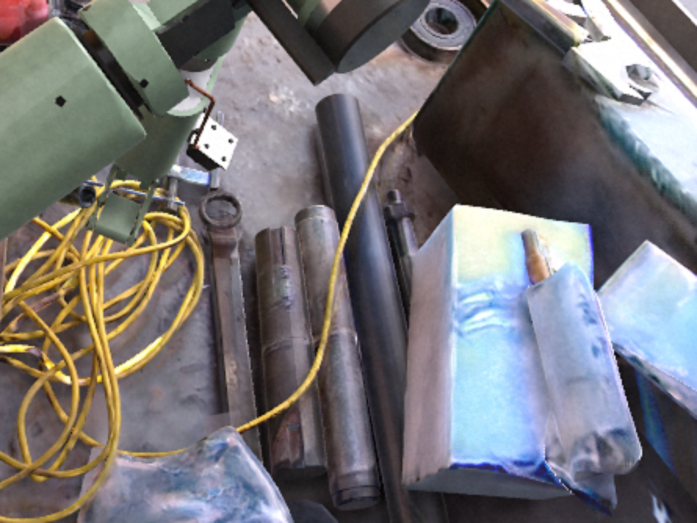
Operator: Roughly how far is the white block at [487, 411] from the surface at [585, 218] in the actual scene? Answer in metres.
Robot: approximately 0.263 metres
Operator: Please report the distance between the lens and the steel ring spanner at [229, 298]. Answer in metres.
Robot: approximately 0.795 metres
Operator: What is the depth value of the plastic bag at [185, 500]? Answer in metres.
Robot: approximately 0.649 metres
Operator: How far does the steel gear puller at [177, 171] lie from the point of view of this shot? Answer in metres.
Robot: approximately 0.834 metres
